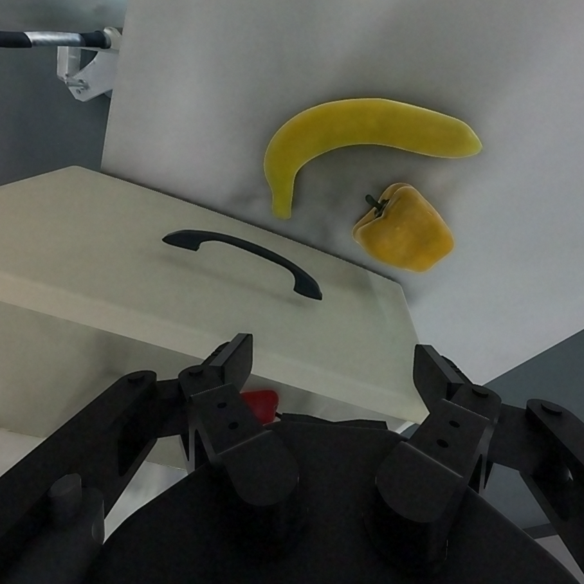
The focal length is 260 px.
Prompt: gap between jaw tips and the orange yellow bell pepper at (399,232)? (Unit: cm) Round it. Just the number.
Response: 12

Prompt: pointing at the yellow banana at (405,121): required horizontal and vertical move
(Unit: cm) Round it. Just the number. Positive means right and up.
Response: (6, 15)

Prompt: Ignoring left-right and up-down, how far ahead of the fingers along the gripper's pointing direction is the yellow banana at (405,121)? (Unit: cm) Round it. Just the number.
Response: 7

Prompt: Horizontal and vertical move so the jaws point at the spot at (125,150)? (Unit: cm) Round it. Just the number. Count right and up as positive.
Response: (-21, 15)

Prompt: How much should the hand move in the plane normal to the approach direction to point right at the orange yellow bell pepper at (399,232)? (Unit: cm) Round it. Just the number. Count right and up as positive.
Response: (6, 7)

